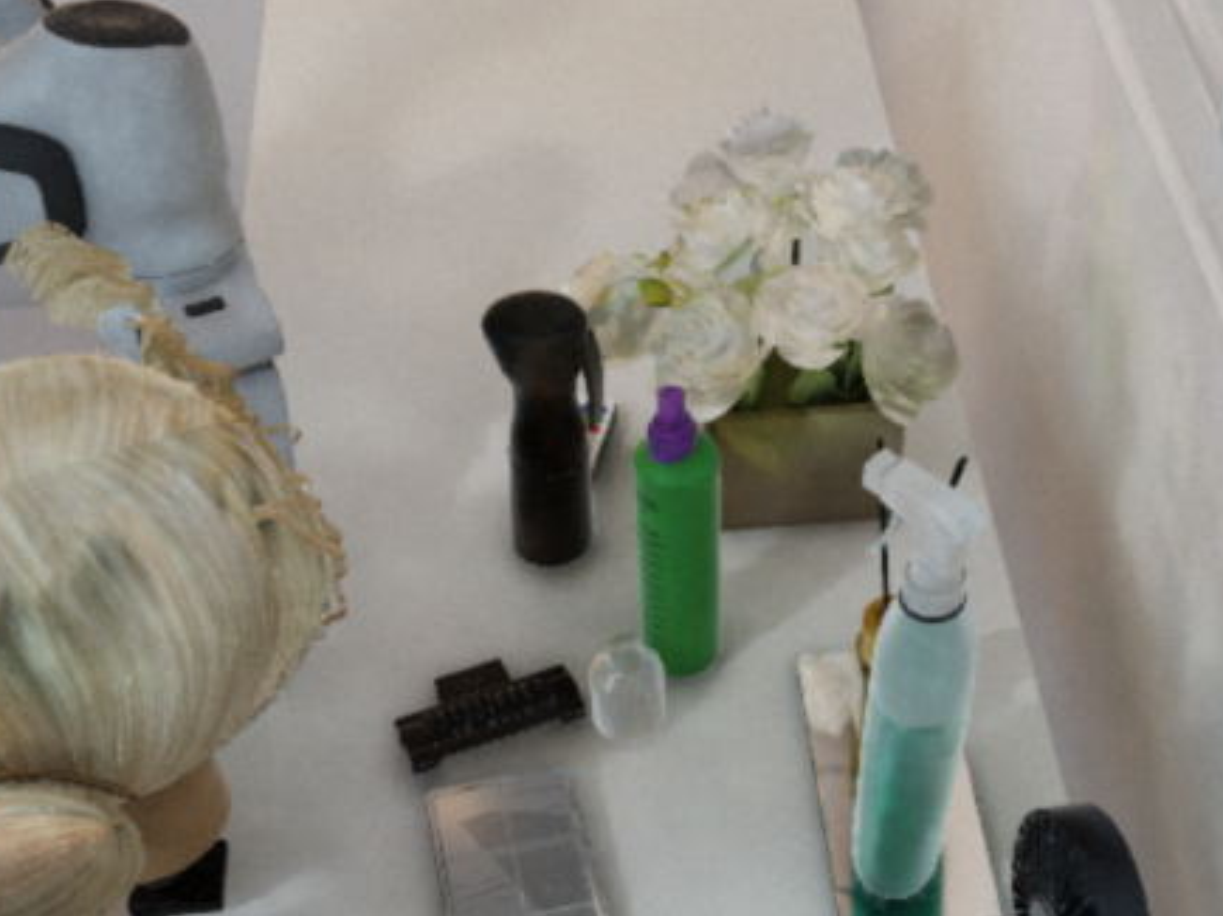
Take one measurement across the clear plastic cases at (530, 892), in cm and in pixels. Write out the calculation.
Real size ≈ 7.8 cm
Edges: (442, 912), (596, 879)
Size in the image = sqrt((596 - 442)^2 + (912 - 879)^2) = 157 px
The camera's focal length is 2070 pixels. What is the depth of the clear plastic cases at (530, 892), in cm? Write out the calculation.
Depth = focal length * real size / size in the image = 2070 * 7.8 / 157 = 102.8 cm
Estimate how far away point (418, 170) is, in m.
1.524
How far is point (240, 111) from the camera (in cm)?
262.3
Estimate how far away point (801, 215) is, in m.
1.194
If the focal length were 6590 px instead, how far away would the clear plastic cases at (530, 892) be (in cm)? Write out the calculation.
Depth = focal length * real size / size in the image = 6590 * 7.8 / 157 = 327.4 cm
